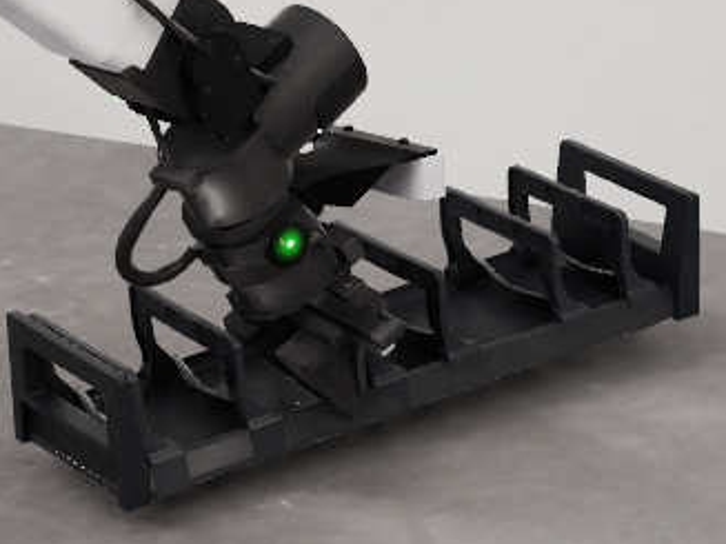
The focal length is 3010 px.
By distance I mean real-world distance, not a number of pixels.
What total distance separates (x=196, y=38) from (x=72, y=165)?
26.69 inches

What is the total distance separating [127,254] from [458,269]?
0.311 m

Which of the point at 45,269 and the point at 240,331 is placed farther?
the point at 45,269

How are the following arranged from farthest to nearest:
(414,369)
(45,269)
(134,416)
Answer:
(45,269), (414,369), (134,416)

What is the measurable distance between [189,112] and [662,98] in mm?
602

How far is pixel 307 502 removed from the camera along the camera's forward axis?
1.621 m

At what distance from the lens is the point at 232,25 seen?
1.488m

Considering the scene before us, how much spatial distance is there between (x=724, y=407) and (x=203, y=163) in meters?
0.393

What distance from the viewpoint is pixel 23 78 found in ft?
7.268

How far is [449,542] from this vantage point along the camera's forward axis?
1.577 m

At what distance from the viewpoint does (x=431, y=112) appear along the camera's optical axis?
2085 mm

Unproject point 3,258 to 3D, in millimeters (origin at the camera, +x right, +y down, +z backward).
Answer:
(-234, -9, -1958)

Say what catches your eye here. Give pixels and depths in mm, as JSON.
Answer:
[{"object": "black dish rack", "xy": [605, 272], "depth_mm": 1763}]

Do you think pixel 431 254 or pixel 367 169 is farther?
pixel 431 254

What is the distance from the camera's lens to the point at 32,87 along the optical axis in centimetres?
221.5

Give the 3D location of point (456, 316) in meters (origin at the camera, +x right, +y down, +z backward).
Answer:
(0.054, 0.026, -1.757)

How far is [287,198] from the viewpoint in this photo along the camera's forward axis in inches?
61.21

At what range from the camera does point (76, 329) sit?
6.057 ft
